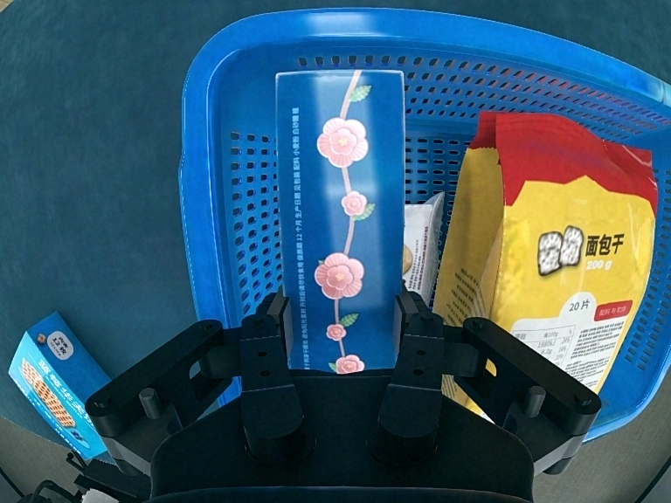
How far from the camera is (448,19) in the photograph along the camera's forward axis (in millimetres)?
104

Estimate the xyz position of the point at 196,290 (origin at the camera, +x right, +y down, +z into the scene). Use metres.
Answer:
(-0.065, 0.018, 0.140)

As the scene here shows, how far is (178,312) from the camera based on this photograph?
0.263m

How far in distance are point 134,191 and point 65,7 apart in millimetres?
241

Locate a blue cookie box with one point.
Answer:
(41, 354)

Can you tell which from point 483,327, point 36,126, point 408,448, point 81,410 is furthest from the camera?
point 81,410

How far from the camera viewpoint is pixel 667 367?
0.500 feet

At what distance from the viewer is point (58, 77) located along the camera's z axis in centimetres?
20.2

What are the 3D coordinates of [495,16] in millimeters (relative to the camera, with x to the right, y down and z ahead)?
(128, -188, 186)

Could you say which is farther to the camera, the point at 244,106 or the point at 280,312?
the point at 244,106

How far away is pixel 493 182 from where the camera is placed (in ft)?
0.440

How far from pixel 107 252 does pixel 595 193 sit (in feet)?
1.173

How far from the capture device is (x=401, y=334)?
0.119m

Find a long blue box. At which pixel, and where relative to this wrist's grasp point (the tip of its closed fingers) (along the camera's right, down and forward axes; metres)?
(352, 218), offset (0.003, -0.038, -0.026)

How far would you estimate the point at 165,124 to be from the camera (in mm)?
219

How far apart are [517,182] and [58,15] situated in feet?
1.423

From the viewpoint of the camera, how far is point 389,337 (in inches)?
5.47

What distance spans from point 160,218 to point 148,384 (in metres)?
0.204

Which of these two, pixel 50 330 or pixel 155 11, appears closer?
pixel 155 11
